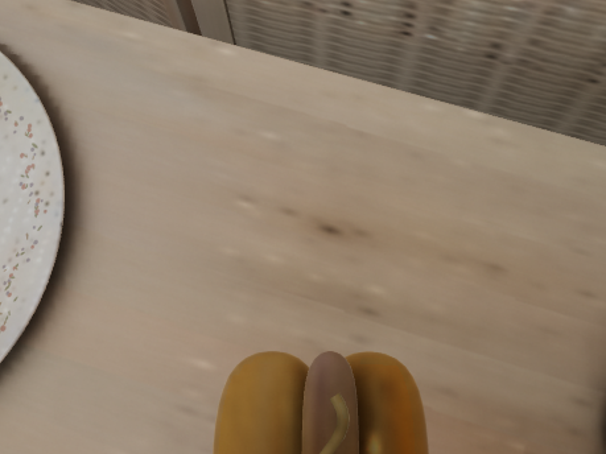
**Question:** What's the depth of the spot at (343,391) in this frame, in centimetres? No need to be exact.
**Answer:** 14 centimetres.

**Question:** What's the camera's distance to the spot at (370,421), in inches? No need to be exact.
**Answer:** 5 inches.

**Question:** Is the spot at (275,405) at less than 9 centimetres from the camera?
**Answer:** Nope.

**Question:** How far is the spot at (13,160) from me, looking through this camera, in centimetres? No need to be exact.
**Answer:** 36 centimetres.

